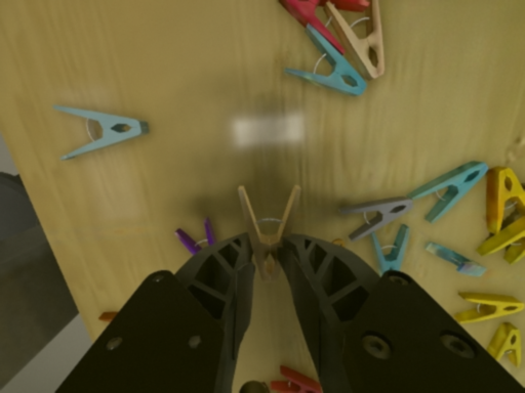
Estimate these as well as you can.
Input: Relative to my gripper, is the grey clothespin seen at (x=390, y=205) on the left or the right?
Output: Right.
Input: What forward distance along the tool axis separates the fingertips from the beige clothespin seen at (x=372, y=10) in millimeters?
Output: About 52 millimetres.
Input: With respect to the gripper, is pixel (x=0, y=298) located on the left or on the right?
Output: Left.
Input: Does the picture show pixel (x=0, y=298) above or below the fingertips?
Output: Below.
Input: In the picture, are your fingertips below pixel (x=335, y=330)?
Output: No.
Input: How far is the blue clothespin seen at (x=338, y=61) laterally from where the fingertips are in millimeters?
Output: Right by 46 millimetres.
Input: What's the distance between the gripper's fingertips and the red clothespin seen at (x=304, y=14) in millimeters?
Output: About 142 millimetres.
